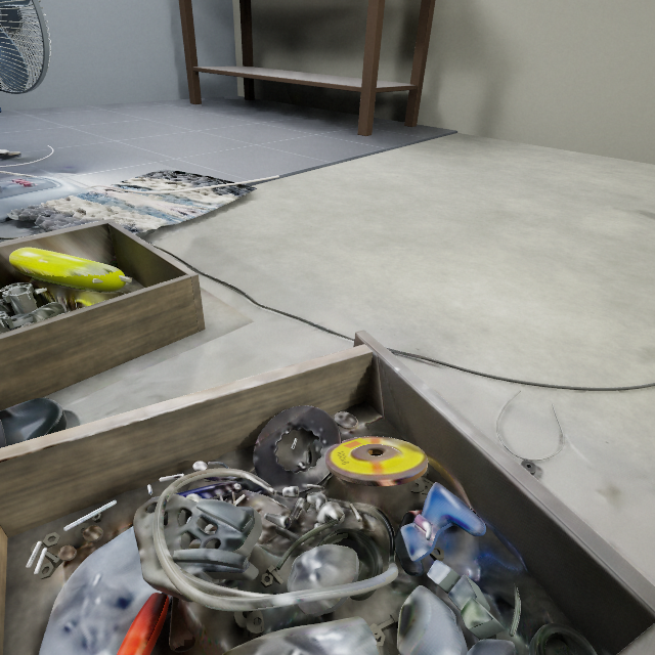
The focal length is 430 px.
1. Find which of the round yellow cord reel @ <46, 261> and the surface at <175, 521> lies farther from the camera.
The round yellow cord reel @ <46, 261>
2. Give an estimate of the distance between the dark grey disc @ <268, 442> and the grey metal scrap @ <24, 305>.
484 mm
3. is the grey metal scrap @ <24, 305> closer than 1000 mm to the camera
Yes
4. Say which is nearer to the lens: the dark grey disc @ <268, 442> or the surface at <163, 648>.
The surface at <163, 648>
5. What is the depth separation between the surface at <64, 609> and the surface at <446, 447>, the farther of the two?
109 mm
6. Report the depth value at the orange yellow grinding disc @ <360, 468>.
431 mm
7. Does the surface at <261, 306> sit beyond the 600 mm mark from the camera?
Yes
